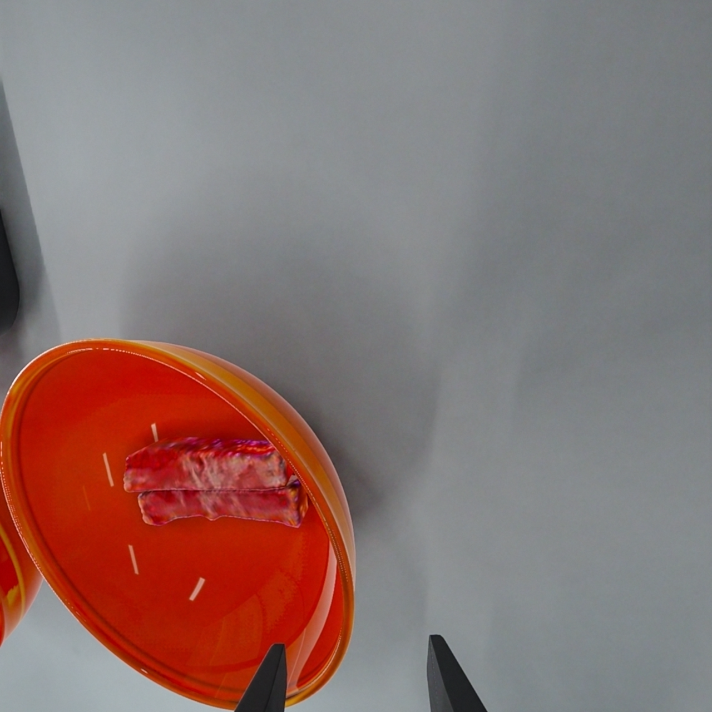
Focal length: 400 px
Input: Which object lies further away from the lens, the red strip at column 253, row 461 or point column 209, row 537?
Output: Point column 209, row 537
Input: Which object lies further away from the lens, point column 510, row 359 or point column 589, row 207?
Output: Point column 510, row 359
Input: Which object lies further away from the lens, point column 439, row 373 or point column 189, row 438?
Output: Point column 189, row 438
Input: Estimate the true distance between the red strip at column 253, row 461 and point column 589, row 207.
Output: Approx. 14.6 cm
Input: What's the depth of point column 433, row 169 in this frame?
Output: Approx. 13.1 cm
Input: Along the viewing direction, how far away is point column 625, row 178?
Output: Approx. 11.5 cm
